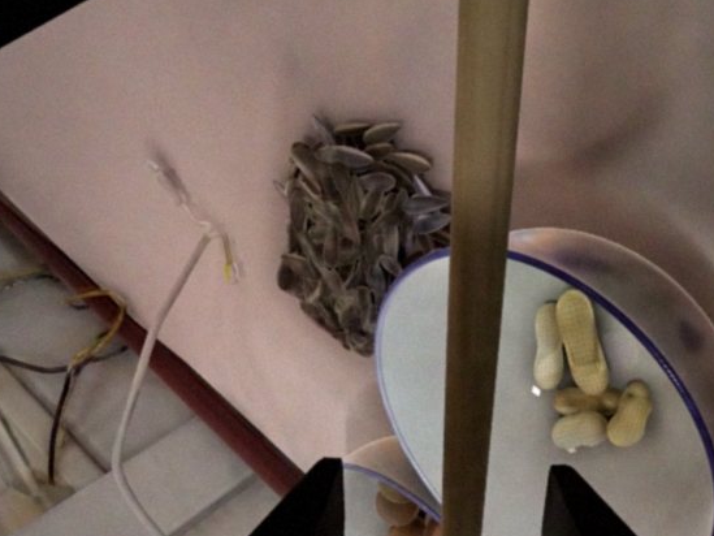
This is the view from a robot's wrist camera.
Which lies at a shorter distance from the camera: the peanut located at [587, 346] or the white cable located at [230, 267]?
peanut

Is it pixel [383, 120] or pixel [415, 526] that's closer to the camera?
pixel [383, 120]

Work out whether pixel [96, 65] or pixel [558, 281] is the more distant one.
pixel [96, 65]

Give me the depth of pixel [428, 232]. [m] Digits only.
0.349

